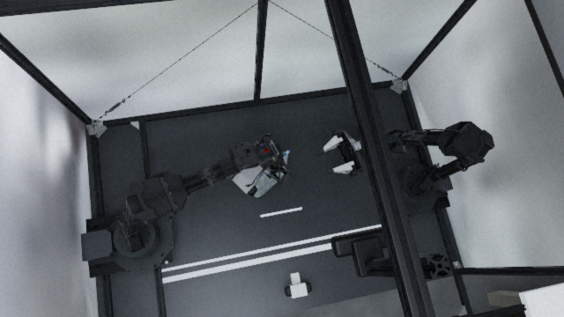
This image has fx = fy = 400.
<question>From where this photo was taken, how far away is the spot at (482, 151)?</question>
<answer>roughly 1.01 meters</answer>
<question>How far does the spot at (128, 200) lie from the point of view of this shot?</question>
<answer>roughly 0.90 meters</answer>
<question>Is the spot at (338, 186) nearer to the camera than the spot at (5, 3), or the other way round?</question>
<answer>the spot at (5, 3)</answer>
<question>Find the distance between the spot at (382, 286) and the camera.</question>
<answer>roughly 1.35 meters</answer>
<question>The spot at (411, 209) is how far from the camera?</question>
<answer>roughly 1.38 meters</answer>
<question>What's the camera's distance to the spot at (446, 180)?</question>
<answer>roughly 1.38 meters</answer>
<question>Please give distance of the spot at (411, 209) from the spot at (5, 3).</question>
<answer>roughly 1.26 meters</answer>
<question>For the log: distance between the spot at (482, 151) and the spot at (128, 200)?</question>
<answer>roughly 0.87 meters</answer>
